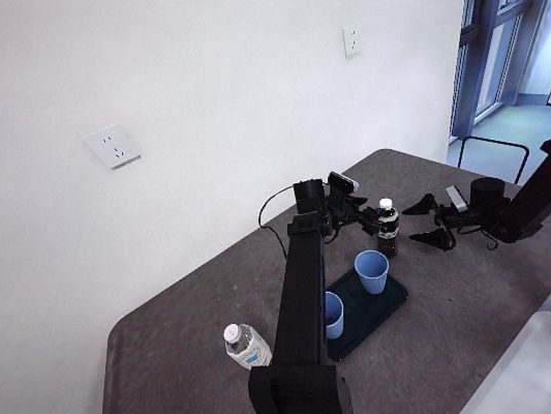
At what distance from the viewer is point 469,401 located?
1.295 feet

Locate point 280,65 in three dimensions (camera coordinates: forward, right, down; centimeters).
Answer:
(73.9, 2.2, -46.3)

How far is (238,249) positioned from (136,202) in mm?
378

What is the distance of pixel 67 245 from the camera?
68.8 centimetres

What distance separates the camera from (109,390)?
2.197ft

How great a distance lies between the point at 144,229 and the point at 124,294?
0.840ft

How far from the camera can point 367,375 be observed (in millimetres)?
481

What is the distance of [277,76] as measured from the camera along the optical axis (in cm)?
74.8

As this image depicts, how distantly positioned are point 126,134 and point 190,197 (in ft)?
0.81

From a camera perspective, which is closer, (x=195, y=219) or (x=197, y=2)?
(x=197, y=2)

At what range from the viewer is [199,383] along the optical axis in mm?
597

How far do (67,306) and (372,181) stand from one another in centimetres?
115.6

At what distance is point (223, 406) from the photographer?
540 mm

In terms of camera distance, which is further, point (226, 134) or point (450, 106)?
point (450, 106)

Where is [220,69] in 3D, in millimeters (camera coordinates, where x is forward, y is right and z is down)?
(670, -154, -398)

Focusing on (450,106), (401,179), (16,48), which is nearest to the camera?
(16,48)

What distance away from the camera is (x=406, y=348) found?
488 mm
